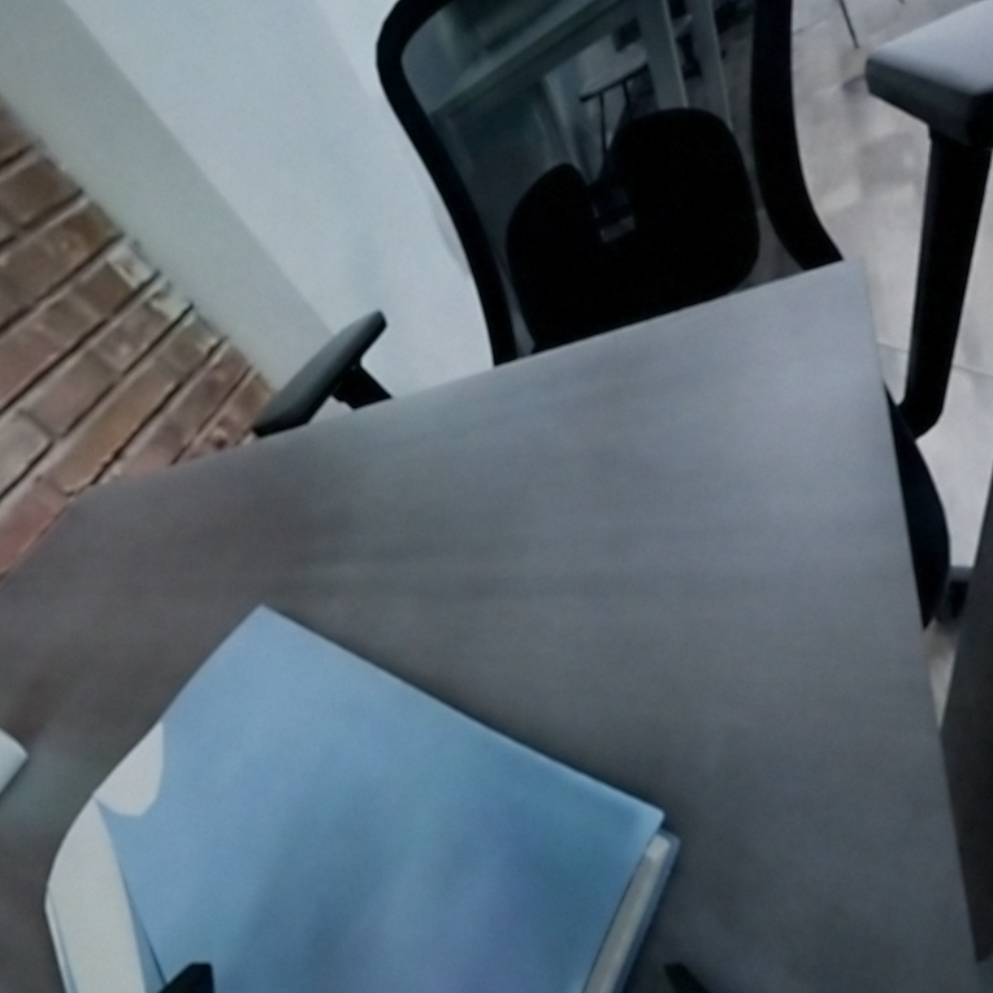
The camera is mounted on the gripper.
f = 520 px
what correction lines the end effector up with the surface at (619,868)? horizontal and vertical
Move the gripper 4.0 centimeters to the right and 1.3 centimeters up.
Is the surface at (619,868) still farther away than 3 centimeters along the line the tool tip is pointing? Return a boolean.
false
